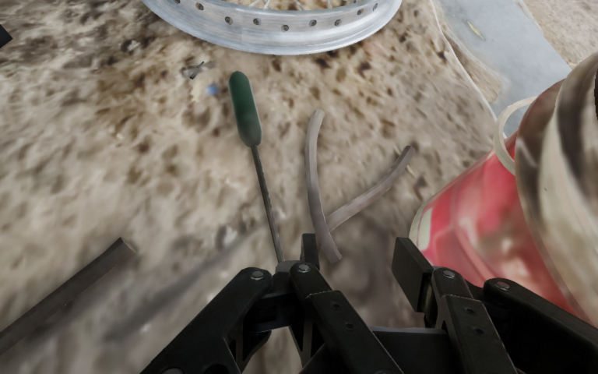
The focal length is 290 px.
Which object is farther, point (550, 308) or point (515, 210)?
point (515, 210)

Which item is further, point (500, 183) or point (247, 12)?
point (247, 12)

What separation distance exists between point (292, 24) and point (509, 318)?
0.360 metres

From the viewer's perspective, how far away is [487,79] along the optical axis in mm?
587

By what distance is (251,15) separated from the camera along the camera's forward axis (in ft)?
1.098

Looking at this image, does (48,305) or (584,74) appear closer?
(584,74)

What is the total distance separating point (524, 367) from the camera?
4.03 inches

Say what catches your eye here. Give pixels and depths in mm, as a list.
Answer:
- silver spoked motorcycle wheel [210,19]: 357 mm
- green handled screwdriver [237,90]: 316 mm
- dark metal rod [30,322]: 214 mm

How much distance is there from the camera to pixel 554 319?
93mm

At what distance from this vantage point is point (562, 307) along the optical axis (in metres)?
0.136

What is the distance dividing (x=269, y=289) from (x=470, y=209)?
0.509 feet

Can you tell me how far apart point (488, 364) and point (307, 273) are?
2.39 inches

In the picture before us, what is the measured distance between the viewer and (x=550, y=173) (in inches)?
5.43

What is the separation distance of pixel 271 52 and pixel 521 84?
0.547 meters

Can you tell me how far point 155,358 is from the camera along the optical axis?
0.234ft

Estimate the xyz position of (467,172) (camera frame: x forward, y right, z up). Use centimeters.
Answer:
(23.0, 13.3, 1.1)

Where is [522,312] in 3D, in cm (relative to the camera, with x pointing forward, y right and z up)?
(10.1, 7.8, -4.4)

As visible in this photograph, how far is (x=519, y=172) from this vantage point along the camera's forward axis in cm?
14.7
